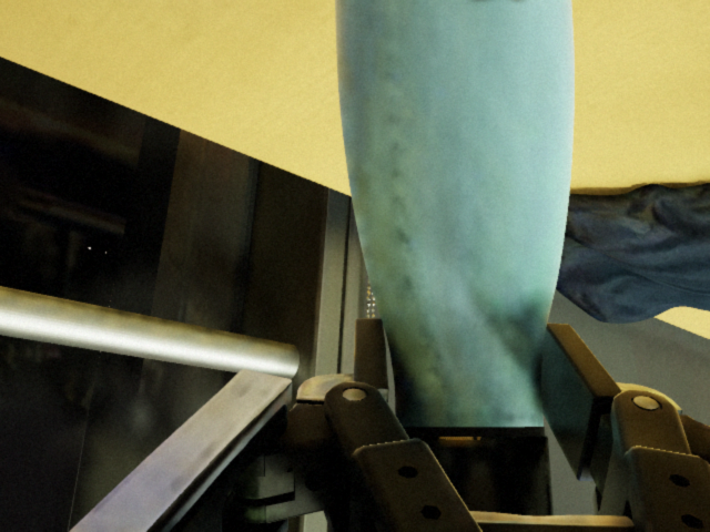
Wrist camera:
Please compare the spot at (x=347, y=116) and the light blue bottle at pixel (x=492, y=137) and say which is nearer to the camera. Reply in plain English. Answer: In this photo, of the spot at (x=347, y=116) and the light blue bottle at pixel (x=492, y=137), the one closer to the camera is the light blue bottle at pixel (x=492, y=137).
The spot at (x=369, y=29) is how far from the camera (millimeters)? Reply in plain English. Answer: The distance between the camera and the spot at (x=369, y=29) comes out to 159 mm.
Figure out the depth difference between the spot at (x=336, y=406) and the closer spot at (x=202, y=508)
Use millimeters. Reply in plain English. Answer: In this image, the spot at (x=336, y=406) is behind the spot at (x=202, y=508) by roughly 25 mm.
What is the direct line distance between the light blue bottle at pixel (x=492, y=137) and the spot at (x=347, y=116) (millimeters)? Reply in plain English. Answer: The light blue bottle at pixel (x=492, y=137) and the spot at (x=347, y=116) are 42 mm apart.
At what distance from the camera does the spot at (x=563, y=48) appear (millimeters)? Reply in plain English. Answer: The distance between the lens and the spot at (x=563, y=48) is 158 mm.
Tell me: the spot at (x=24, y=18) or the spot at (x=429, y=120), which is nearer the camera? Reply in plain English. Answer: Of the two, the spot at (x=24, y=18) and the spot at (x=429, y=120), the one nearest the camera is the spot at (x=429, y=120).
